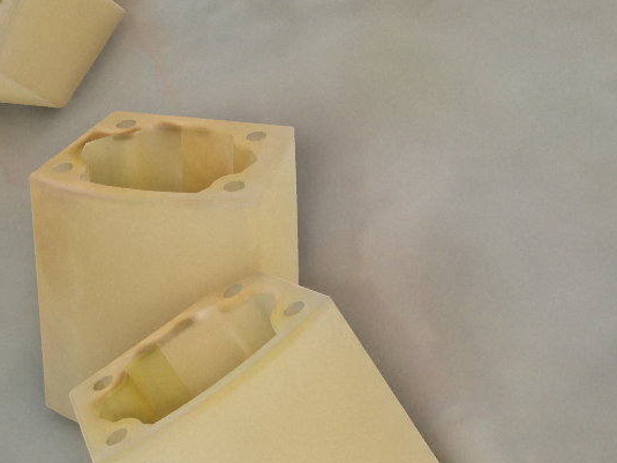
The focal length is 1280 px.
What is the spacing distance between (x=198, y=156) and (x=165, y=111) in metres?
0.043

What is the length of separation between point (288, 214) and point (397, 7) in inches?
2.43

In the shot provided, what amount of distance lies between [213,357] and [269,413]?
0.82 inches

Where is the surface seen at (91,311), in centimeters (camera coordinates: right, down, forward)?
(-3.2, 1.2, 18.5)

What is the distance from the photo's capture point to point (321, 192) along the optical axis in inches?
8.42

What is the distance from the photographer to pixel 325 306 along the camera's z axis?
16.1 centimetres

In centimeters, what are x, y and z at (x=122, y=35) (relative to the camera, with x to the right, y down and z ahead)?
(-3.6, -3.8, 25.0)

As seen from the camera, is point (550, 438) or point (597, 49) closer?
point (550, 438)

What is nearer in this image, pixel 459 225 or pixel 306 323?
pixel 306 323

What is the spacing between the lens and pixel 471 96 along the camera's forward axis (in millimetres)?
219

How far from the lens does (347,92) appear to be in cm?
22.6

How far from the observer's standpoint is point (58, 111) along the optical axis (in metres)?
0.241

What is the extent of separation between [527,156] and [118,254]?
0.231 feet

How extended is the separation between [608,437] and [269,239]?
0.054 metres

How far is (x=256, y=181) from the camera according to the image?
6.96 inches

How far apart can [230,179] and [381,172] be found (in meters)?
0.042

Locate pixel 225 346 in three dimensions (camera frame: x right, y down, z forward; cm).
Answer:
(-1.1, 1.6, 17.5)

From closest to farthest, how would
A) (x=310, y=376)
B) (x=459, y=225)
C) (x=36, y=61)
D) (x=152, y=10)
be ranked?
(x=310, y=376), (x=459, y=225), (x=36, y=61), (x=152, y=10)

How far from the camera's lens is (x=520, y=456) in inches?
6.96

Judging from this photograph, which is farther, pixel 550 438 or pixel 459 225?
pixel 459 225

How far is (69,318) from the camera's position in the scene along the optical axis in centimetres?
18.8

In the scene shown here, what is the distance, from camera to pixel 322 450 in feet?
0.522

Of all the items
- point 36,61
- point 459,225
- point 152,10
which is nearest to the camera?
point 459,225
